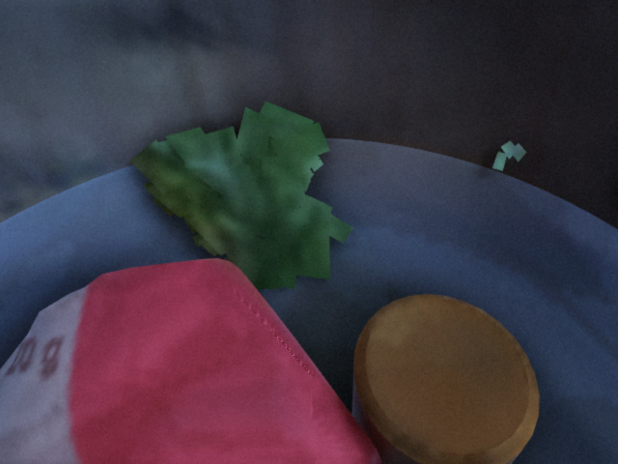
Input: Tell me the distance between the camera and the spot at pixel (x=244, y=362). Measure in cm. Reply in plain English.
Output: In camera coordinates, the spot at pixel (x=244, y=362) has a depth of 8.0 centimetres.
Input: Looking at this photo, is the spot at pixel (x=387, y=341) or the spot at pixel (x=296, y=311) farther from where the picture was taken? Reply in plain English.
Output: Out of the spot at pixel (x=387, y=341) and the spot at pixel (x=296, y=311), the one further from the camera is the spot at pixel (x=296, y=311).
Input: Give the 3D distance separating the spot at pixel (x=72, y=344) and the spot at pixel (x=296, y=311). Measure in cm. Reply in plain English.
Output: The spot at pixel (x=72, y=344) and the spot at pixel (x=296, y=311) sit about 5.1 centimetres from each other.
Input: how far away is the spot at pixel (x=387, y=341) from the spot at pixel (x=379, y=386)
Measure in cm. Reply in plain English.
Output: As the crow flies, the spot at pixel (x=379, y=386) to the spot at pixel (x=387, y=341) is 0.8 centimetres.
